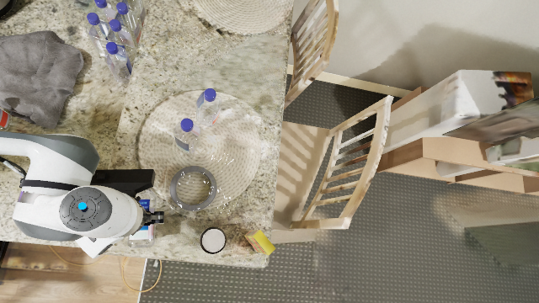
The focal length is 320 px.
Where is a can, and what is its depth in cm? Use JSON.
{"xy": [213, 236], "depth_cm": 78.2}
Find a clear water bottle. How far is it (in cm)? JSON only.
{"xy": [114, 65], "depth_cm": 94.5}
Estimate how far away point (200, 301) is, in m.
1.724
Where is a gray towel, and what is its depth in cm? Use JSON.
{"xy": [24, 80], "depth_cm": 95.4}
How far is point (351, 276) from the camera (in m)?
1.944
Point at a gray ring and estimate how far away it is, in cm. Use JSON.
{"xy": [202, 193], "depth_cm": 88.1}
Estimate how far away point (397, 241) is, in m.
2.069
